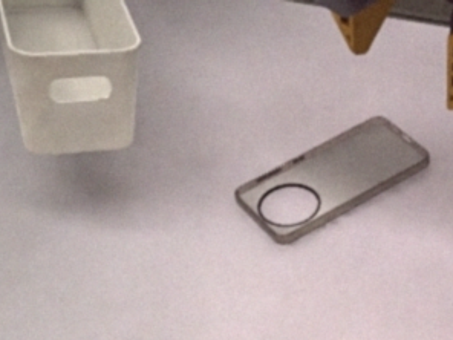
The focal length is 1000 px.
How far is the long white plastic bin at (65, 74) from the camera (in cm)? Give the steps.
True size ≈ 9.9 cm
Edge pixels: (9, 77), (137, 77)
Size in the image = 137 − 9 = 128 px
Depth = focal length × true size ÷ size in the image = 1000 × 9.9 ÷ 128 = 77.3 cm
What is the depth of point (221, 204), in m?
0.85
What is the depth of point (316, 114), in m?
0.92
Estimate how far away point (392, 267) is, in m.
0.79
